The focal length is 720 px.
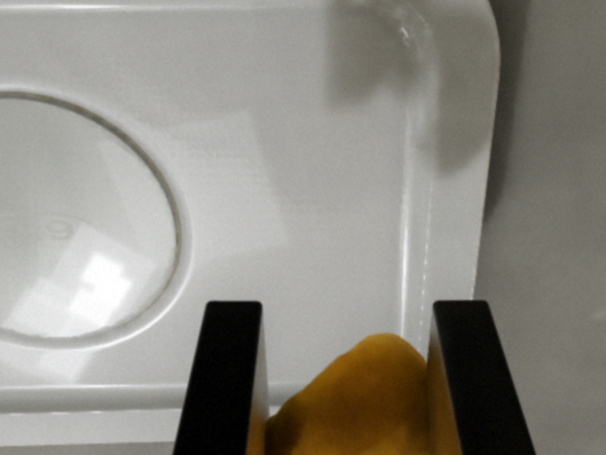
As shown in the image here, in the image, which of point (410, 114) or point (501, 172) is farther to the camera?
point (501, 172)

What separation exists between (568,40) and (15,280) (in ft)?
0.385

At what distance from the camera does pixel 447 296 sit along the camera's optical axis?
0.136m

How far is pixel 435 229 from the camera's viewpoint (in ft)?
0.423

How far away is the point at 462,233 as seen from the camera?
12.9cm

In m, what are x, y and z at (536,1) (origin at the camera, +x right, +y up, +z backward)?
(0.046, 0.044, -0.140)

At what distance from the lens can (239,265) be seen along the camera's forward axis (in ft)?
0.444

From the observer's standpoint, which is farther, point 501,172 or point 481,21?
point 501,172

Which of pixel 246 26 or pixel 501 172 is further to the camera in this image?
pixel 501 172

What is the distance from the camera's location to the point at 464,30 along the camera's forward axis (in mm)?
111

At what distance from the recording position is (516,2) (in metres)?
0.140

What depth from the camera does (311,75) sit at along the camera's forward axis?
11.7 centimetres

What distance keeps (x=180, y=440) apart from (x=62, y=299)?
0.078m

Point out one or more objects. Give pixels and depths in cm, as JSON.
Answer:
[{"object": "cheese puff", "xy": [372, 417], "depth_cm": 8.5}]

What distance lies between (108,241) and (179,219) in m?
0.014

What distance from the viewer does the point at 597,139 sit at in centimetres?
15.5

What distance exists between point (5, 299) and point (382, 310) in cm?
7.2

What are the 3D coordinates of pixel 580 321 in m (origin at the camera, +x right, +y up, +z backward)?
(0.070, -0.024, -0.180)
